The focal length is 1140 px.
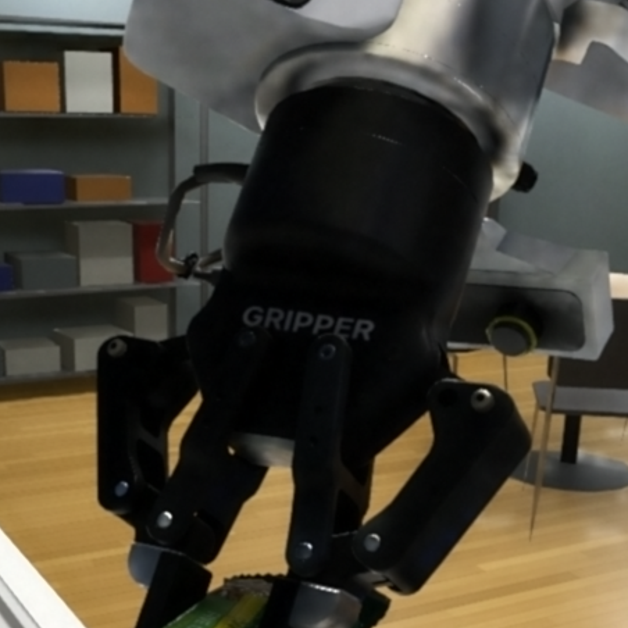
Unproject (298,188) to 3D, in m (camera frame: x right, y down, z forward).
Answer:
(-0.005, -0.035, 0.325)

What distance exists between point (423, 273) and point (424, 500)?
2.64 inches

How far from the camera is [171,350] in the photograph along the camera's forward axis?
1.169 feet

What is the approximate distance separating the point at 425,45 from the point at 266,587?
0.539 ft

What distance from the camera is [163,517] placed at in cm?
31.9

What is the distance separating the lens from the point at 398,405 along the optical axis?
0.315m

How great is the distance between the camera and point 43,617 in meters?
1.141

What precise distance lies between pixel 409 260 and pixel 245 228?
1.91 inches

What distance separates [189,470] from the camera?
0.323 meters

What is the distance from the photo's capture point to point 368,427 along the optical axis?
0.314 meters

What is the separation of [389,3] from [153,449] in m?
0.148

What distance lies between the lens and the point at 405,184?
12.80 inches

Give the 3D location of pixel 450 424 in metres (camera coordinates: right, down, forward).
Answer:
(0.036, 0.029, 0.300)

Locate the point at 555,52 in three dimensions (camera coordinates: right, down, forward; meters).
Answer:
(0.078, -0.083, 0.384)

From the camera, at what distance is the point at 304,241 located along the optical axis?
0.321m

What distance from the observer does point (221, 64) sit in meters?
0.360
